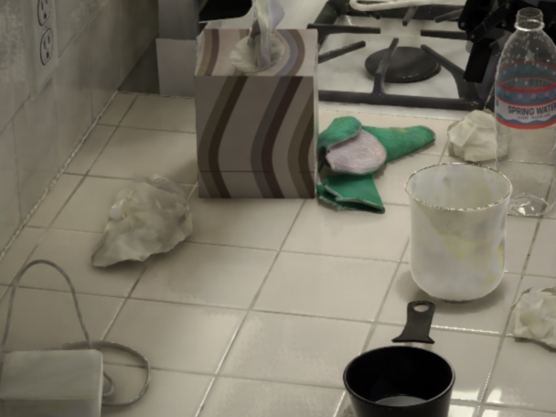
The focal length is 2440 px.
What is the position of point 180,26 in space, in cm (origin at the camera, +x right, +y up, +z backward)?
(-9.9, 18.6, -249.1)

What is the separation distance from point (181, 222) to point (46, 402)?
350 millimetres

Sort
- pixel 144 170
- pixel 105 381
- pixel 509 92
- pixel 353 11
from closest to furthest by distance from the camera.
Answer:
pixel 105 381 < pixel 509 92 < pixel 144 170 < pixel 353 11

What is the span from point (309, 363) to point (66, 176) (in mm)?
426

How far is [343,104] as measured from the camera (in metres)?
2.536

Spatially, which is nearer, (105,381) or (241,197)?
(105,381)

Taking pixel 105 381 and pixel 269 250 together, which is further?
pixel 269 250

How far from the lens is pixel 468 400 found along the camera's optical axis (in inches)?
78.33

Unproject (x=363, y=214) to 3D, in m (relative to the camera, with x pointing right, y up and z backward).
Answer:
(0.080, -0.006, -2.284)

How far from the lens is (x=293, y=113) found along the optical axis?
227.2cm

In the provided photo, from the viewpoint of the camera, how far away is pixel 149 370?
203.0 cm

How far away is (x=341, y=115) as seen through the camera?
2.478 metres

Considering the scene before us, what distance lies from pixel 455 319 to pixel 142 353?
273mm

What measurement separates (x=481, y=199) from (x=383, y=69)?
1.381 feet

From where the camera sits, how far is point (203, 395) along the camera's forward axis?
2.004 metres

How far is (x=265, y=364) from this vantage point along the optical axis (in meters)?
2.046

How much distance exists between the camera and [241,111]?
227.3cm
